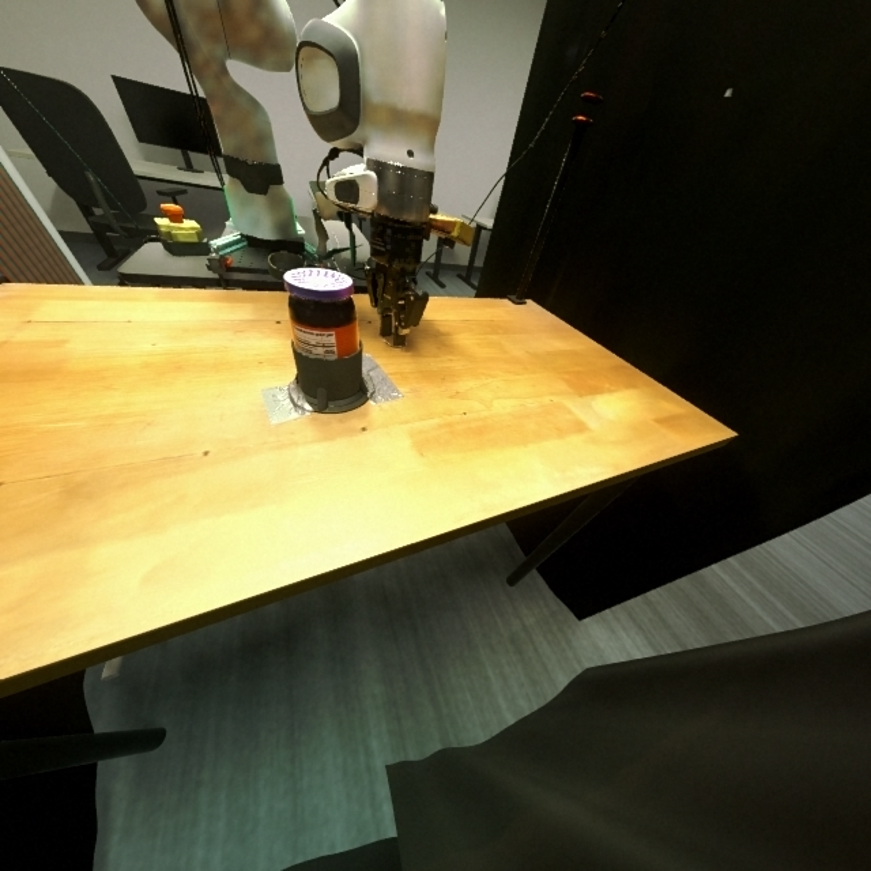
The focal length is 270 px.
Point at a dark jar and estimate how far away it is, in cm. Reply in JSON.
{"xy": [316, 335], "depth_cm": 27.8}
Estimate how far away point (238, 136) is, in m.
0.57
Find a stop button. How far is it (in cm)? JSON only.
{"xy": [174, 232], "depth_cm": 62.8}
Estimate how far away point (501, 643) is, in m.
0.91
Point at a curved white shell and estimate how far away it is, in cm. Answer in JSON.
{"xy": [327, 208], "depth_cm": 62.3}
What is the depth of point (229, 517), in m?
0.23
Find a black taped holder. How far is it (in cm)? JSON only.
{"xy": [336, 377], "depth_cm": 31.5}
